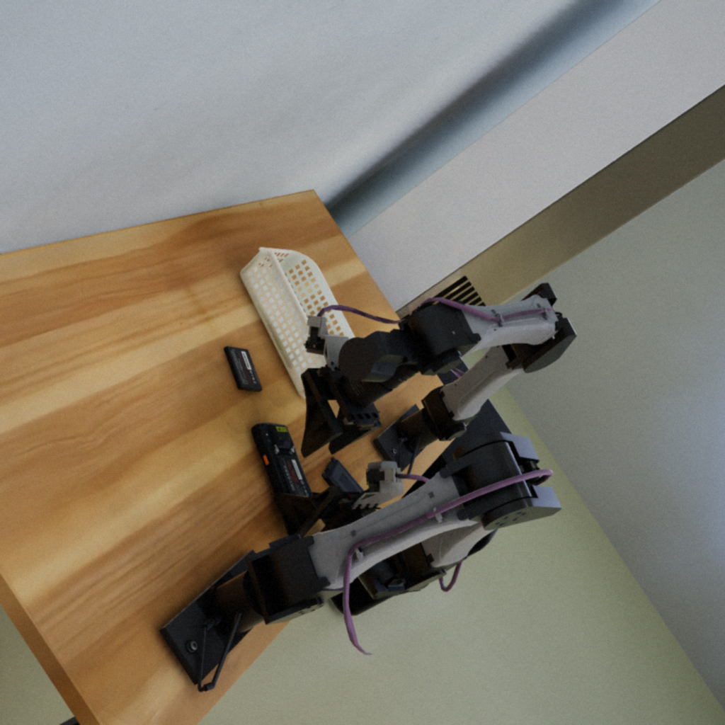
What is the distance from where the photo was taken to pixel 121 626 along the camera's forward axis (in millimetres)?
1050

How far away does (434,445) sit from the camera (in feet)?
6.09

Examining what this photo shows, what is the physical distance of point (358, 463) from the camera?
1608 mm

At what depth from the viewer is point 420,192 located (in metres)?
2.08

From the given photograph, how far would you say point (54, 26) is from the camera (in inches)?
31.01

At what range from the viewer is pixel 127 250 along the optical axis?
141.2 centimetres

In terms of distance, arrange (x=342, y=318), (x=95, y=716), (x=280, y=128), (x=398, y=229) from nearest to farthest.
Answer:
1. (x=95, y=716)
2. (x=280, y=128)
3. (x=342, y=318)
4. (x=398, y=229)

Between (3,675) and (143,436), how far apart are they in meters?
0.79

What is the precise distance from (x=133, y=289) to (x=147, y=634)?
517 millimetres

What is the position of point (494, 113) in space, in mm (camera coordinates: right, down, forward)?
(362, -681, 2623)

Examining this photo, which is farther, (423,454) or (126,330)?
(423,454)

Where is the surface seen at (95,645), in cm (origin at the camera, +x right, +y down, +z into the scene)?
(-28.2, 29.8, 101.1)

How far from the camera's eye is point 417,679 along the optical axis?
2.70m

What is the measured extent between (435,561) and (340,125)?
2.716ft

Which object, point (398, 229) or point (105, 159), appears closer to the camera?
point (105, 159)

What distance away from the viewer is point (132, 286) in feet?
4.51

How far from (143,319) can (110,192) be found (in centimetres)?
19.3
